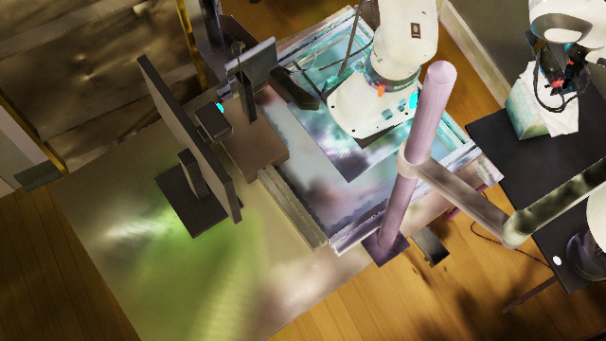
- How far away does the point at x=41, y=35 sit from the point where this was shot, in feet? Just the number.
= 5.7
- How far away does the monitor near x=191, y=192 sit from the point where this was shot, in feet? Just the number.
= 5.3
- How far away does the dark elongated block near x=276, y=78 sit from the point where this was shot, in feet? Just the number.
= 5.4
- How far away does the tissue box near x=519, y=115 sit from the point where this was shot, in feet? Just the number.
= 5.5
